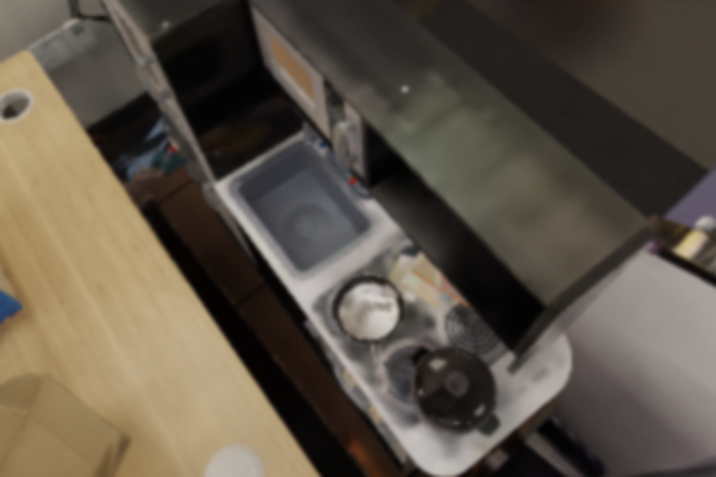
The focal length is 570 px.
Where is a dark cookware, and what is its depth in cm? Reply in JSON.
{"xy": [439, 395], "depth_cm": 79.9}
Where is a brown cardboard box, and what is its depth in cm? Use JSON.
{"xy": [37, 464], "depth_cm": 79.7}
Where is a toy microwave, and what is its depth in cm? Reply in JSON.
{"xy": [331, 120], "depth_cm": 79.7}
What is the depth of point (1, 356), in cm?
98.7
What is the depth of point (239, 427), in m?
0.90
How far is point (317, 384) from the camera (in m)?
1.57
